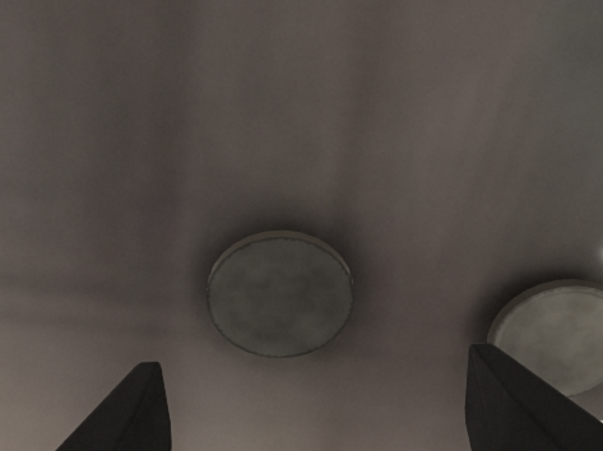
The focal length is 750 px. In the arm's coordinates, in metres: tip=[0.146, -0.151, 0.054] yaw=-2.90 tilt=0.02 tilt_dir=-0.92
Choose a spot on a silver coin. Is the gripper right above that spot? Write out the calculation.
Silver coin: at (310, 296)
Going straight down, the gripper lands at: (307, 291)
Error right in the picture ~ 0.001 m
Error up in the picture ~ -0.001 m
Picture right, in the arm's axes = (cos(yaw), sin(yaw)) = (cos(-2.90), sin(-2.90)) = (-0.971, -0.239)
Picture up, in the arm's axes = (-sin(yaw), cos(yaw)) = (0.239, -0.971)
Move = error right * picture right + error up * picture up = 0.001 * (-0.971, -0.239) + (-0.001) * (0.239, -0.971) = (-0.001, 0.001) m
New position = tip + move = (0.146, -0.151) + (-0.001, 0.001) = (0.145, -0.150) m
Distance to move = sqrt((-0.001)**2 + 0.001**2) = 0.001 m
Lined up (within 0.02 m)? 0.001 < 0.02, so yes
